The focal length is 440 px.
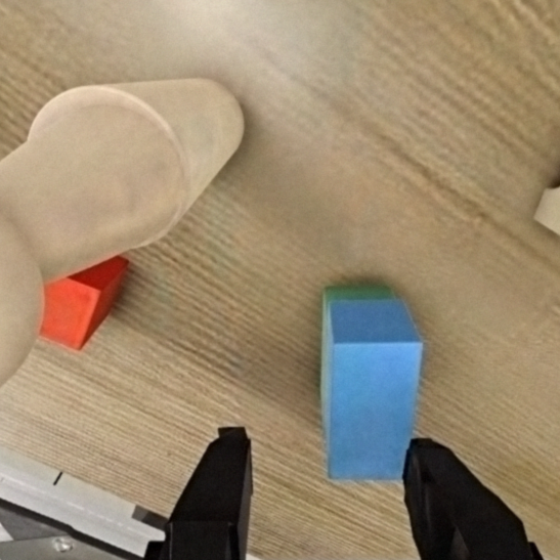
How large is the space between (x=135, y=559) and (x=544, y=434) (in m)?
0.244

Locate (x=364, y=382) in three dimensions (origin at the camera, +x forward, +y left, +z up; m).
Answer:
(0.137, -0.027, -0.032)

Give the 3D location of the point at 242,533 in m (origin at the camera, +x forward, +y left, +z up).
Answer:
(0.109, 0.009, -0.063)

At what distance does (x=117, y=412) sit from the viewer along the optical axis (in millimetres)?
223

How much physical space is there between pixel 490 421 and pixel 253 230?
0.151 meters

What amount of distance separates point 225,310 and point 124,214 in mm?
136

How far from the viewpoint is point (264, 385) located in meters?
0.213

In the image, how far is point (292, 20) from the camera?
5.87 inches

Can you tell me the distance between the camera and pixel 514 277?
0.603ft

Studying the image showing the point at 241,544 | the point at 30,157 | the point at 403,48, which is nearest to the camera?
the point at 30,157

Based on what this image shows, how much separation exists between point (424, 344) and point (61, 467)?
202 millimetres

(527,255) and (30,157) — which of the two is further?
(527,255)

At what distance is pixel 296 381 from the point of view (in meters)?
0.211

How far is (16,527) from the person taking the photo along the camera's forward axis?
0.839ft

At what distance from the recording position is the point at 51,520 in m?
0.257

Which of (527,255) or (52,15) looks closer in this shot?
(52,15)

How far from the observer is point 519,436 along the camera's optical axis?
0.220 m
